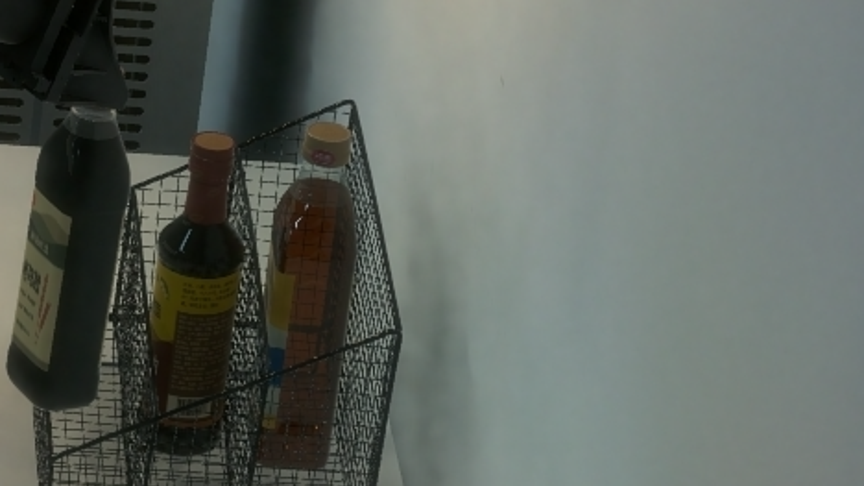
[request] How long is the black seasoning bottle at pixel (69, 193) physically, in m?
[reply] About 0.21 m.
